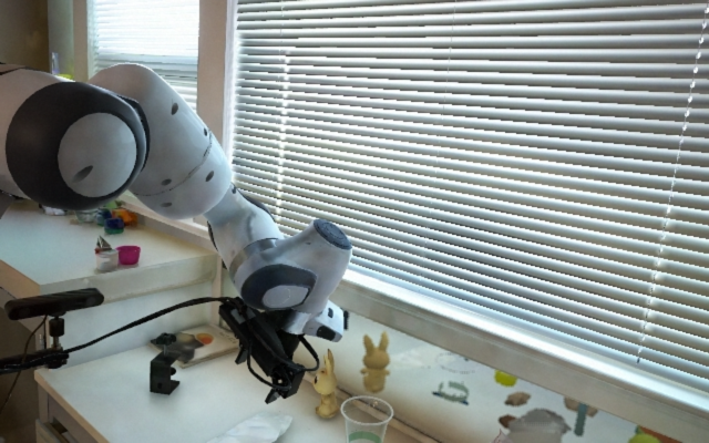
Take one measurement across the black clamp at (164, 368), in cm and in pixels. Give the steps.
Real size ≈ 13.0 cm
Edge pixels: (163, 394), (166, 332)
Size in pixels = √((166 − 163)² + (394 − 332)²) = 62 px
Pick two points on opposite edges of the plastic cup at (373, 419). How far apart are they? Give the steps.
Real size ≈ 8.1 cm
Edge pixels: (344, 419), (391, 419)
Size in pixels = 391 − 344 = 47 px
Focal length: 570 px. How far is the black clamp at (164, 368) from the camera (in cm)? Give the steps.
Distance = focal length × real size / size in pixels = 570 × 13.0 / 62 = 119.5 cm
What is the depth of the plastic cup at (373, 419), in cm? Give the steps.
Distance = focal length × real size / size in pixels = 570 × 8.1 / 47 = 98.2 cm
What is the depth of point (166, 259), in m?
1.45
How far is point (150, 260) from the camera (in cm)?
143.1
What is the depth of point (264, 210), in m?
0.87
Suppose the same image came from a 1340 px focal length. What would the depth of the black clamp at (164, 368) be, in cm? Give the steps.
Distance = focal length × real size / size in pixels = 1340 × 13.0 / 62 = 281.0 cm
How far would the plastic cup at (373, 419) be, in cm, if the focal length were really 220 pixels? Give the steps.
Distance = focal length × real size / size in pixels = 220 × 8.1 / 47 = 37.9 cm
